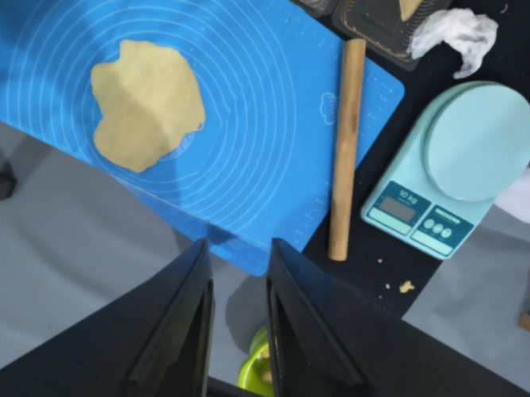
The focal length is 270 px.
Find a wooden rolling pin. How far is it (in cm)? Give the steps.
Pixel: (338, 240)
Endpoints: (338, 260), (354, 39)
Apparent size = sqrt((354 - 338)**2 + (260 - 39)**2) = 222 px
Actual size ~ 27.4 cm
Depth = focal length * actual size / apparent size = 270 * 27.4 / 222 = 33.3 cm
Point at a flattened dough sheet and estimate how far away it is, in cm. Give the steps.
Pixel: (162, 104)
Endpoints: (93, 136), (188, 64)
Apparent size = sqrt((188 - 93)**2 + (136 - 64)**2) = 119 px
Actual size ~ 14.7 cm
Depth = focal length * actual size / apparent size = 270 * 14.7 / 119 = 33.4 cm
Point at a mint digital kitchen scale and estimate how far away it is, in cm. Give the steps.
Pixel: (414, 190)
Endpoints: (406, 134), (499, 193)
Apparent size = sqrt((499 - 406)**2 + (193 - 134)**2) = 110 px
Actual size ~ 14.4 cm
Depth = focal length * actual size / apparent size = 270 * 14.4 / 110 = 35.3 cm
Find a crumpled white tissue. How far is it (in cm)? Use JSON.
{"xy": [463, 34], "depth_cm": 32.4}
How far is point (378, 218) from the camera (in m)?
0.369
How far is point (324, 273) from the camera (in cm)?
5.9
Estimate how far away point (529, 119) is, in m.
0.335
